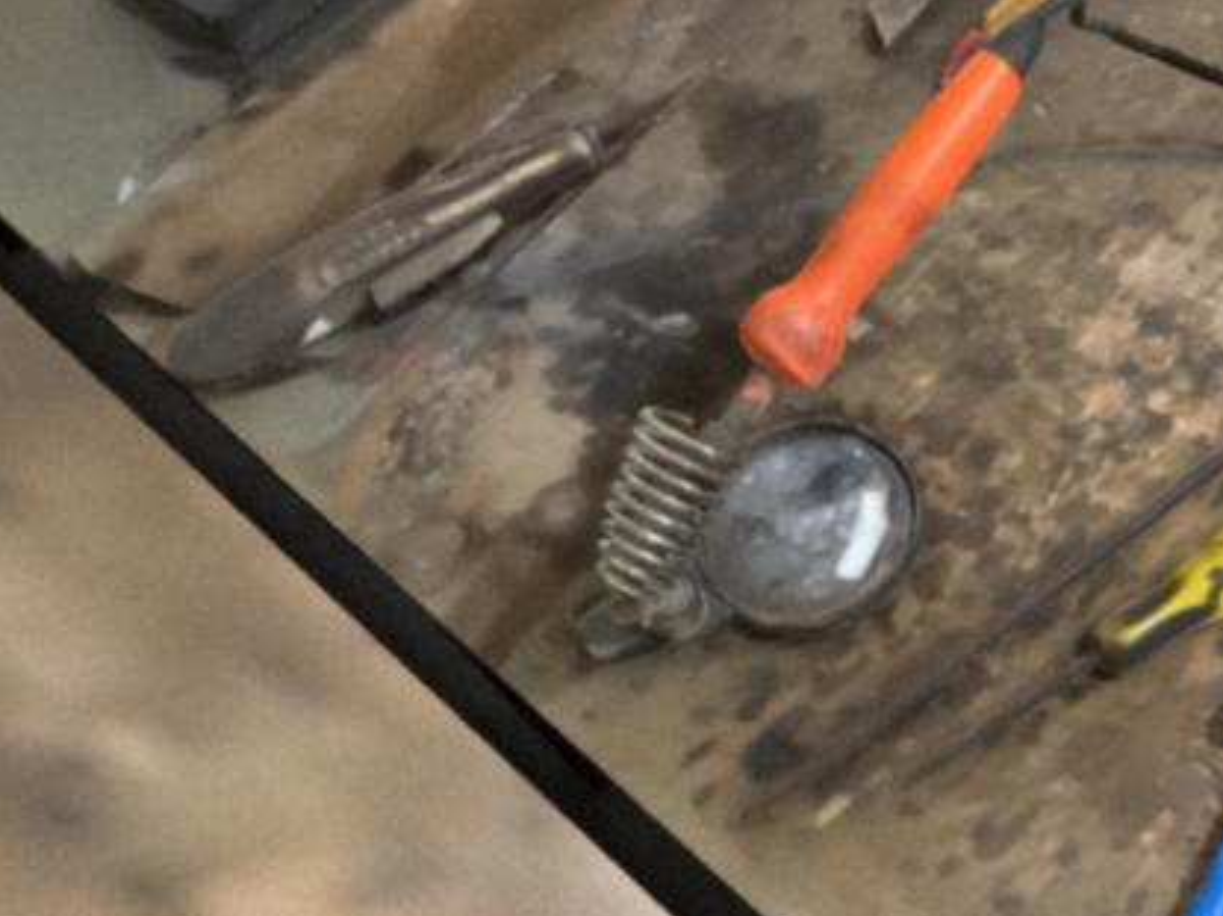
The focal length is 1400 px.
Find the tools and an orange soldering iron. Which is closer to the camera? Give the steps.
Tools: at (340, 269), depth ≈ 52.5 cm
Orange soldering iron: at (982, 95), depth ≈ 39.1 cm
Compare the depths: 39.1 < 52.5
Answer: orange soldering iron
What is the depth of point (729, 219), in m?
0.536
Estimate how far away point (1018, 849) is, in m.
0.447
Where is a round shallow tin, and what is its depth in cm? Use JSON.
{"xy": [847, 528], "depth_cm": 47.6}
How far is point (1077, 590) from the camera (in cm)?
47.3
